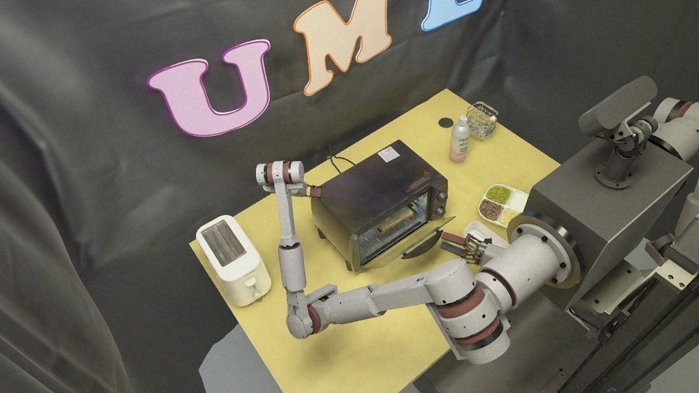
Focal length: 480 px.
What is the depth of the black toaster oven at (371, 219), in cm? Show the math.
Physical size ~ 40.0 cm
Edge pixels: (331, 243), (444, 176)
Size in the image = sqrt((444 - 331)**2 + (243 - 176)**2) = 131 px
Distance = focal length * physical size / size in the image = 480 * 40.0 / 131 = 146.6 cm
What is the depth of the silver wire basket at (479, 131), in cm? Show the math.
Physical size ~ 13.6 cm
Edge pixels: (476, 138), (484, 103)
Size in the image = sqrt((484 - 476)**2 + (138 - 103)**2) = 36 px
Distance = focal length * physical size / size in the image = 480 * 13.6 / 36 = 181.3 cm
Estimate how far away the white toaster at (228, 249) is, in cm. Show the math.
Physical size ~ 27.4 cm
Edge pixels: (211, 221), (258, 298)
Size in the image = sqrt((258 - 211)**2 + (298 - 221)**2) = 90 px
Distance = focal length * physical size / size in the image = 480 * 27.4 / 90 = 146.1 cm
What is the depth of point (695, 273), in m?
0.857
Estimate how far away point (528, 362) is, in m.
1.642
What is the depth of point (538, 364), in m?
1.636
